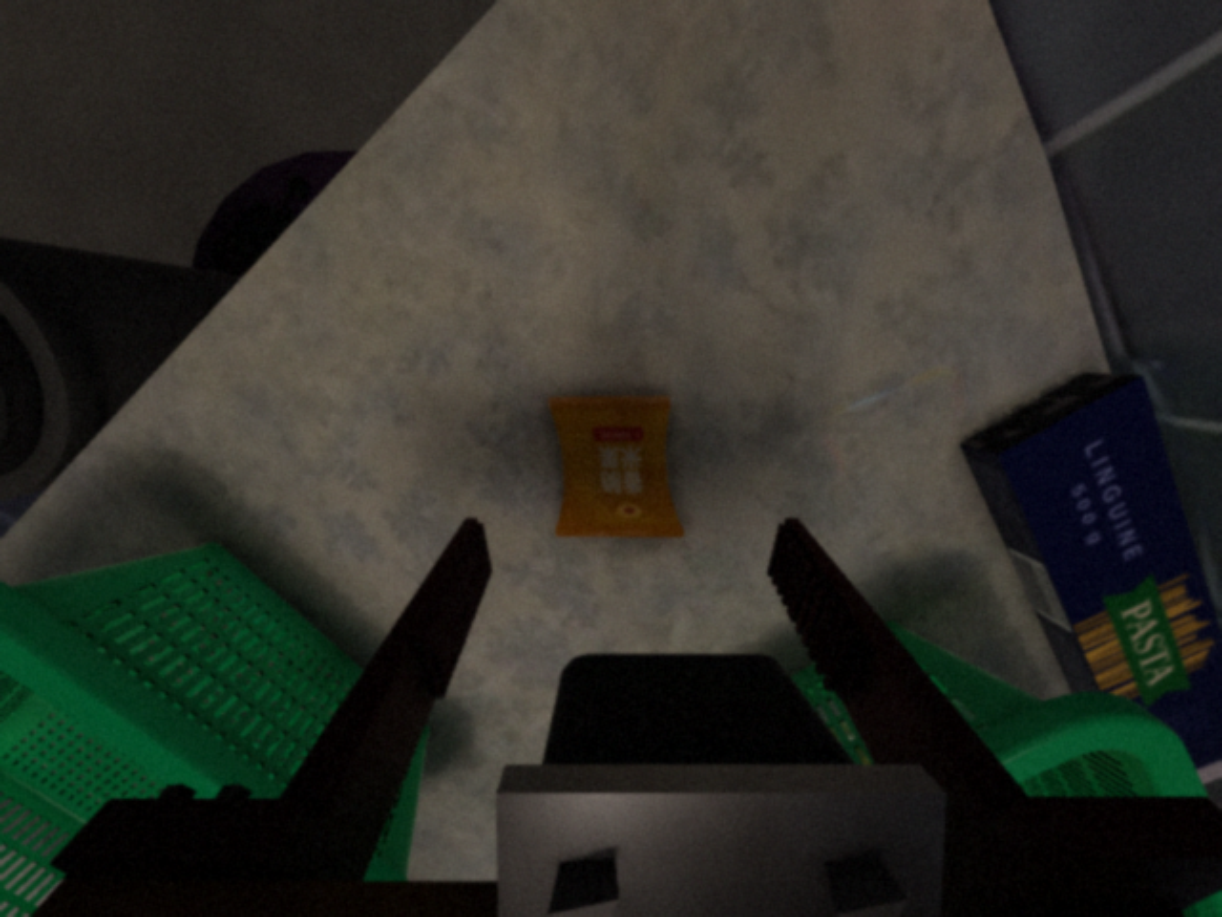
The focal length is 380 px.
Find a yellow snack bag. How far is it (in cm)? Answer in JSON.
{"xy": [610, 484], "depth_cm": 19.7}
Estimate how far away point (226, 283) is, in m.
0.337
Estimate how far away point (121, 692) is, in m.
0.138
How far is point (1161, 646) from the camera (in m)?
0.216
